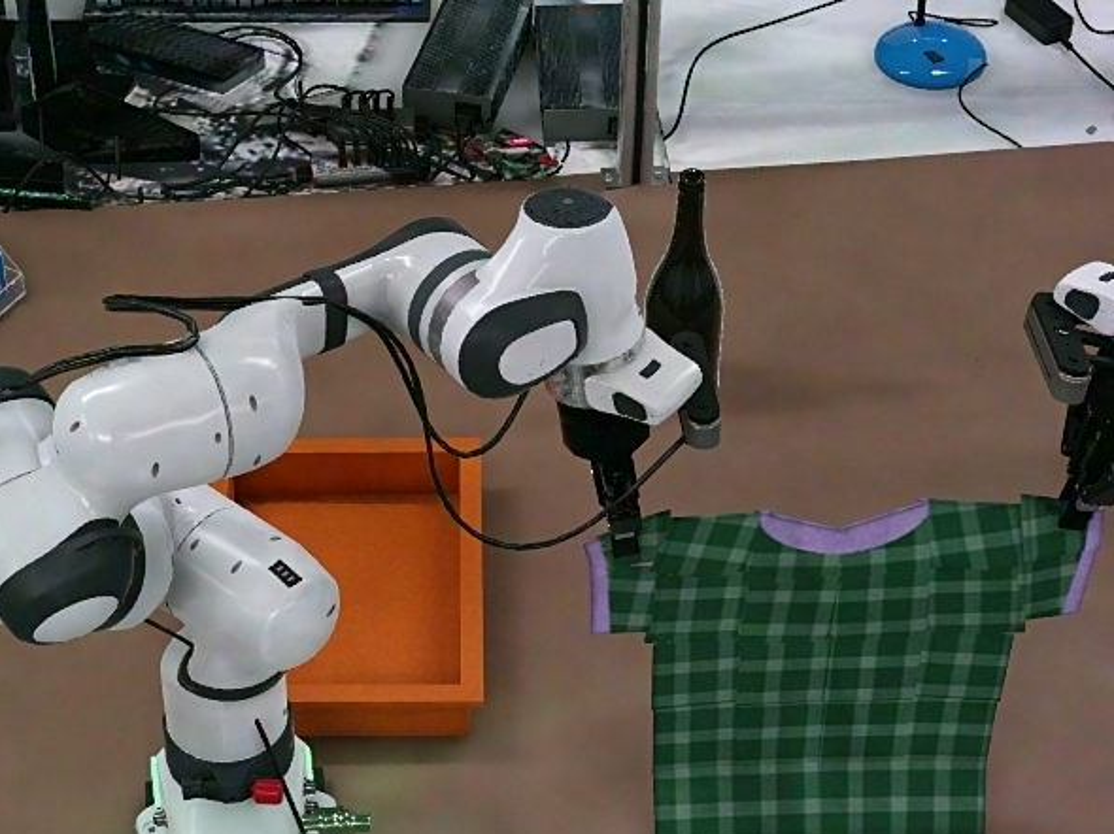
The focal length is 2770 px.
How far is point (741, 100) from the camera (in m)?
3.52
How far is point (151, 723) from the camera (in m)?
2.73
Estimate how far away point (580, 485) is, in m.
2.97
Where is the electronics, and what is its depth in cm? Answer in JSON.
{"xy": [535, 151], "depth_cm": 339.5}
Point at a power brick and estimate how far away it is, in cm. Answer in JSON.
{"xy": [1037, 16], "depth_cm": 358.8}
